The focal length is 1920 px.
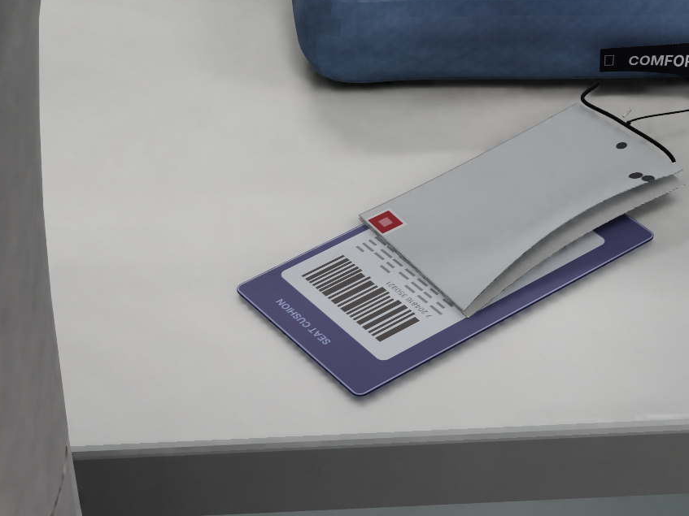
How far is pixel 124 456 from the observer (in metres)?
0.485

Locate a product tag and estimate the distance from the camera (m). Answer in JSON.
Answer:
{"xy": [411, 301], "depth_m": 0.523}

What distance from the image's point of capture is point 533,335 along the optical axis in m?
0.515

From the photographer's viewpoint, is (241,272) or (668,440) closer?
(668,440)

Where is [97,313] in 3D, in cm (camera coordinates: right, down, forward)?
(-6.7, 1.5, 52.3)

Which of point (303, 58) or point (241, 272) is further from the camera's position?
point (303, 58)

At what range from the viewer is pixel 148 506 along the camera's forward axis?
0.497 m

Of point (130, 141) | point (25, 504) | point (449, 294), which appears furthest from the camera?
point (130, 141)

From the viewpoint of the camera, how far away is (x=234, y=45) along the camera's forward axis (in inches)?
24.61

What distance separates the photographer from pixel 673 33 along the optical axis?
23.10 inches

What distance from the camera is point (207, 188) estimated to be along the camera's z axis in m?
0.566

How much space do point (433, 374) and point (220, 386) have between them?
56 millimetres

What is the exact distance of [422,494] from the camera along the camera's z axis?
49.9 cm

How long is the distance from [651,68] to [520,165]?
0.195 feet

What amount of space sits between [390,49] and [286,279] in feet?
0.313

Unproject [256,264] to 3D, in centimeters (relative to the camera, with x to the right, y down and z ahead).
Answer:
(-2.5, 0.2, 53.9)

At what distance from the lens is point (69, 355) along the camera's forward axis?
51.0 centimetres
